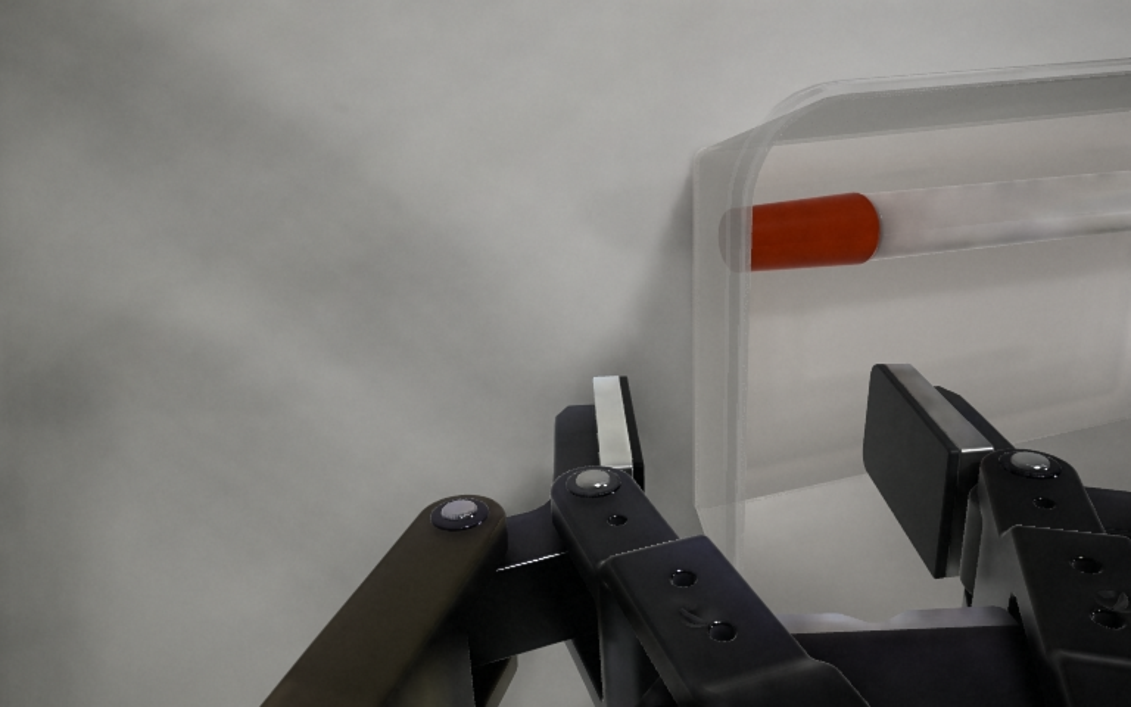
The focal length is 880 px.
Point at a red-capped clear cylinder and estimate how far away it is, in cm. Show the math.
Location: (844, 215)
Endpoints: (938, 187), (943, 251)
Apparent size = sqrt((943 - 938)**2 + (251 - 187)**2) = 64 px
True size ~ 1.4 cm
Depth = focal length * true size / apparent size = 880 * 1.4 / 64 = 19.2 cm
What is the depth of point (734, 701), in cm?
7.2
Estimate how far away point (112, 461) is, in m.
0.170
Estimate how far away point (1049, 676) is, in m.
0.078
